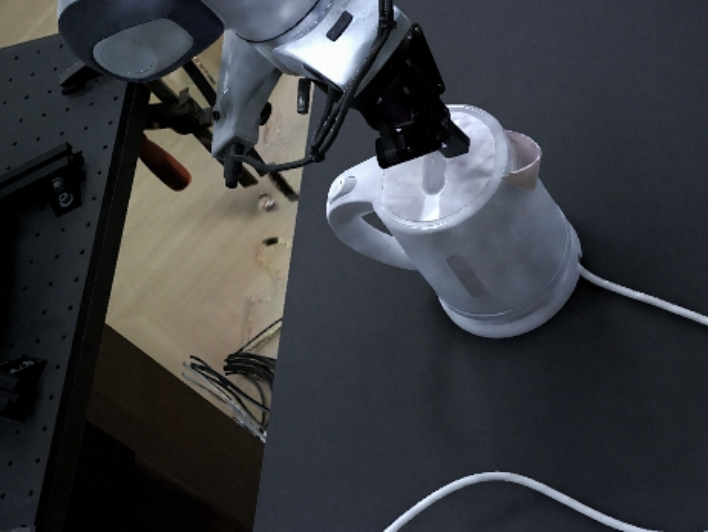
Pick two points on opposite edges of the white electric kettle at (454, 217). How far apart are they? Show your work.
Actual size ≈ 14.3 cm
Endpoints: (420, 272), (509, 130)
Size in the image = √((509 − 420)² + (272 − 130)²) = 168 px
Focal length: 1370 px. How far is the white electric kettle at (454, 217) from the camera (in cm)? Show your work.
Distance = focal length × actual size ÷ size in the image = 1370 × 14.3 ÷ 168 = 116.6 cm
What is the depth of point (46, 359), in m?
1.253
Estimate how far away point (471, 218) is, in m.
1.080
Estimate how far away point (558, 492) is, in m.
1.096
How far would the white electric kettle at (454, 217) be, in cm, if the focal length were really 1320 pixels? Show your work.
Distance = focal length × actual size ÷ size in the image = 1320 × 14.3 ÷ 168 = 112.4 cm
